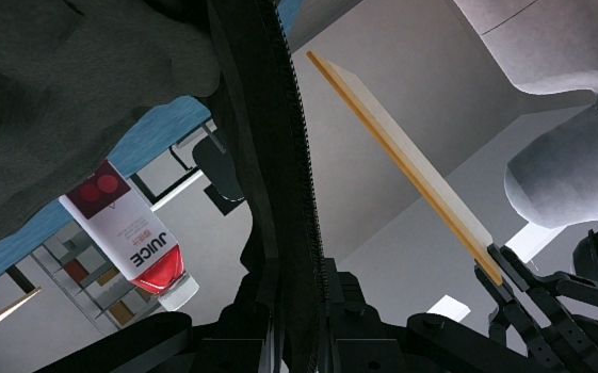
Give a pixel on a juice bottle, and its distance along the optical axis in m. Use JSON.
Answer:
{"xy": [110, 208], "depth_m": 0.450}

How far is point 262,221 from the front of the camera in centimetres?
18.4

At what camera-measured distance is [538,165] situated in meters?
0.490

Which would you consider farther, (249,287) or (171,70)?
(171,70)

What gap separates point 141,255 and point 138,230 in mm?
25

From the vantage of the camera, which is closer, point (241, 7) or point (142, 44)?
point (241, 7)

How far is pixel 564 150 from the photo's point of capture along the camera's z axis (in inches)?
18.71

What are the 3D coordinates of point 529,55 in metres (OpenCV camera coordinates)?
(0.230, -0.130, 0.444)

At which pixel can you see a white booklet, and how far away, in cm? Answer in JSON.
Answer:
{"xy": [479, 248], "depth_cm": 31.2}

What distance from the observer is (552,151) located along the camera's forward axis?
483 mm

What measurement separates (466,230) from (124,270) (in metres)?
0.330

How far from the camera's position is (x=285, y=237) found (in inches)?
4.52

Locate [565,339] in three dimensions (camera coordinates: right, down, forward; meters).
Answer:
(0.191, 0.110, 0.318)

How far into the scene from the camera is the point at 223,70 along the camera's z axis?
14.0 cm

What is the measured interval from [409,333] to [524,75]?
0.439m

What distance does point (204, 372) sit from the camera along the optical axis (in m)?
0.079

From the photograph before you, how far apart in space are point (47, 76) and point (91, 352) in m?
0.153

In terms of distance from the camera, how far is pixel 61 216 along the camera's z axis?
74.0cm

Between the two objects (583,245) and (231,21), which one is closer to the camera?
(231,21)
